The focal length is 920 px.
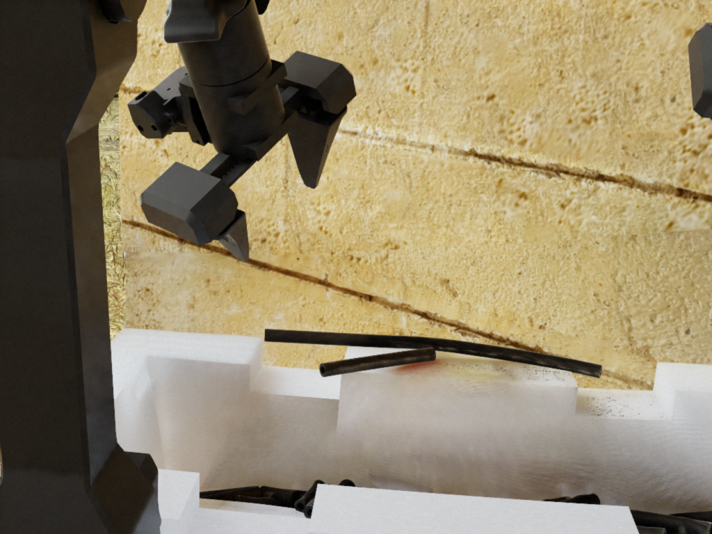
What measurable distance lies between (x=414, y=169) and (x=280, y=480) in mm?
428

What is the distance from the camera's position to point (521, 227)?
1014 mm

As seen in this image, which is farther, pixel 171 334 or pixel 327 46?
pixel 327 46

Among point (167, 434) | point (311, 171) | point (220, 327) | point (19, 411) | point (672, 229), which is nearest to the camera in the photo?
point (19, 411)

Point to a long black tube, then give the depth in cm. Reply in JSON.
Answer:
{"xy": [577, 364], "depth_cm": 79.3}

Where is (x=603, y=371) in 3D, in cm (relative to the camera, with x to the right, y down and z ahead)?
(26.6, 11.2, 98.8)

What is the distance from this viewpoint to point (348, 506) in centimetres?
57.8

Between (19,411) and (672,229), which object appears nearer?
(19,411)

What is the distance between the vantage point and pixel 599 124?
0.935 meters

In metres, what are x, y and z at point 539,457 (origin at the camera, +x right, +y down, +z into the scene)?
(0.157, 0.163, 0.790)

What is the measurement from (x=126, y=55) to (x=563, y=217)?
708 millimetres

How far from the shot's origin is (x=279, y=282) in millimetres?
1260

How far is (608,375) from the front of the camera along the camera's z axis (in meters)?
0.985

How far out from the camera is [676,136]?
0.889 m

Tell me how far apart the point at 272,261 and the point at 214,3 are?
0.714 metres

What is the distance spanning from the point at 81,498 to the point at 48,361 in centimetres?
6.3

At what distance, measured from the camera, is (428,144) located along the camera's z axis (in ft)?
3.509

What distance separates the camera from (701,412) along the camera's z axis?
765 millimetres
